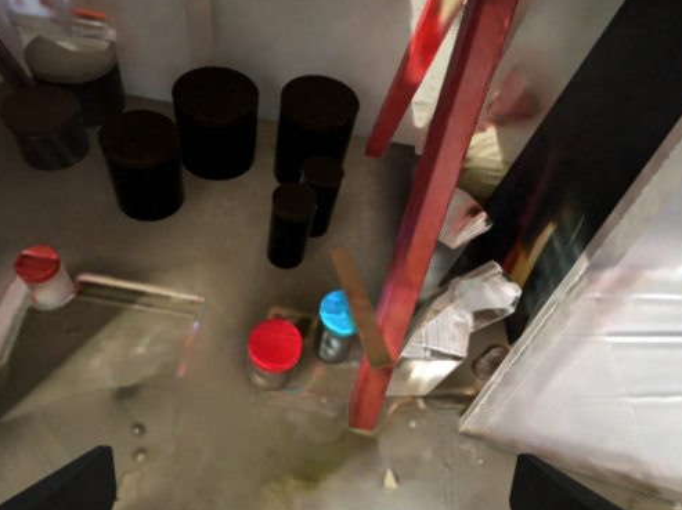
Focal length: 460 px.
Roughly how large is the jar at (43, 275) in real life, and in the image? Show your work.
Physical size ≈ 12.4 cm
Endpoints: (29, 249), (58, 303)
Size in pixels = √((58 − 29)² + (303 − 249)²) = 61 px
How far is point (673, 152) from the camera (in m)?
0.515
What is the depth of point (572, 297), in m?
0.648
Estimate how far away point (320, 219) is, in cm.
104.7
